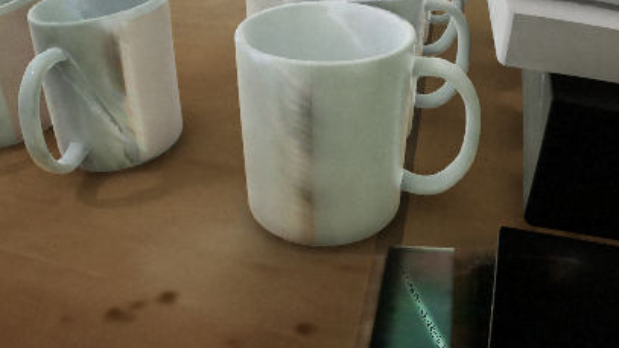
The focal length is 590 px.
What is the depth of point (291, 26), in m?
0.293
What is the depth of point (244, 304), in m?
0.257
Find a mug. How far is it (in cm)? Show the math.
Position in the image: (314, 180)
Edges: (241, 129), (480, 111)
Size in pixels = √((480 - 241)² + (129 - 111)²) = 240 px
Physical size ≈ 11.2 cm
Distance from the camera = focal length · physical size / size in pixels = 590 · 11.2 / 240 = 27.5 cm
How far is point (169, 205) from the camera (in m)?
0.311
